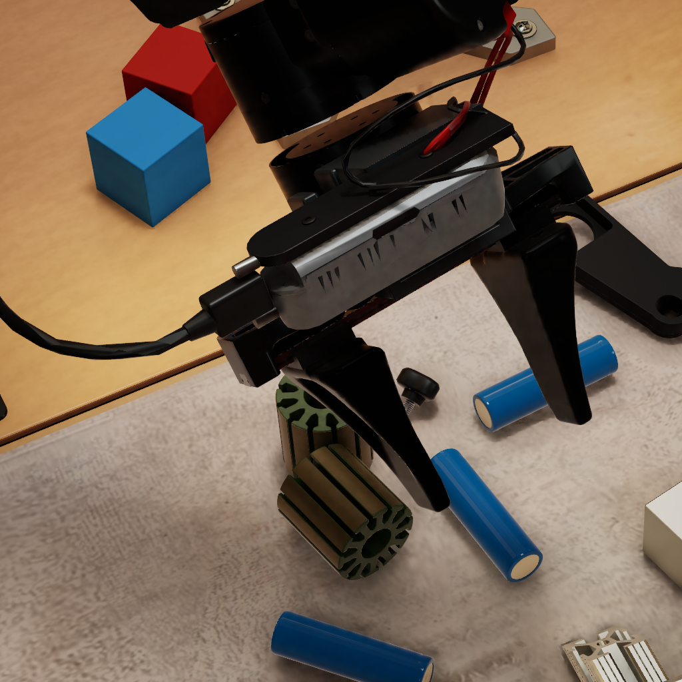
Prompt: camera to the ribbed cylinder at (x=362, y=504) distance pls
Response: It's about 990 millimeters away.

Prompt: Quick one: depth of the small black knob at (x=412, y=378)?
Response: Somewhere near 1059 millimeters.

Prompt: Compute the depth difference, the spot at pixel (x=298, y=513) minus the spot at pixel (x=310, y=98).
Response: by 191 millimeters

